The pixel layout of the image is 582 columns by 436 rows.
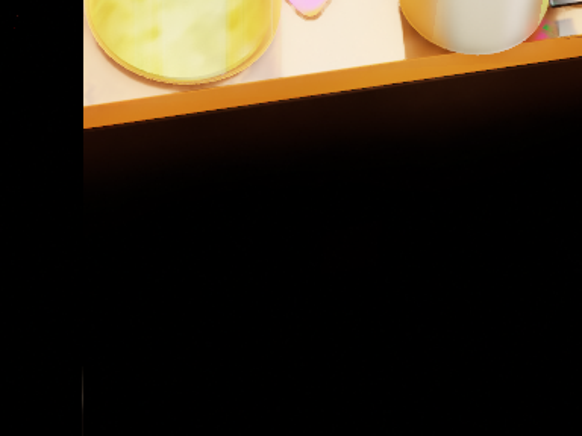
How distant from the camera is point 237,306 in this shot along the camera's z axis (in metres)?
2.29

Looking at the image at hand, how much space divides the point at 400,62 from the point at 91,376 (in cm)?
31.5

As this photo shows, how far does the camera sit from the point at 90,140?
2110 mm

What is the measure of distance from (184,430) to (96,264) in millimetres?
210

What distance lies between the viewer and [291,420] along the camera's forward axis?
241.3 cm

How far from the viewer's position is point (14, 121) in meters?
1.77

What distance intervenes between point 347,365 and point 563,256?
14.6 cm

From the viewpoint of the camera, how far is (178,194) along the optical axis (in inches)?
85.54

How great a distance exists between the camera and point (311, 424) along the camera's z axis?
7.950ft

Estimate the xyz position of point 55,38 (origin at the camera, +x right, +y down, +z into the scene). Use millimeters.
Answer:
(-97, -74, 1725)

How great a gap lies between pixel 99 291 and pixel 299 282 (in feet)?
0.37

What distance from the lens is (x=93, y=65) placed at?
2099mm

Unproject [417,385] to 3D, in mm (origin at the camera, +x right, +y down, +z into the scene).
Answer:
(73, 96, 2408)

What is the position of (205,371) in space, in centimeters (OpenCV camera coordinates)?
(-4.8, 8.6, 234.3)

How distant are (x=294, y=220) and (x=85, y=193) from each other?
127 millimetres

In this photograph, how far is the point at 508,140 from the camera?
2.19 m

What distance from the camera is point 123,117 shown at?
6.893 feet

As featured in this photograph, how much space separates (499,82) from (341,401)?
1.072 ft
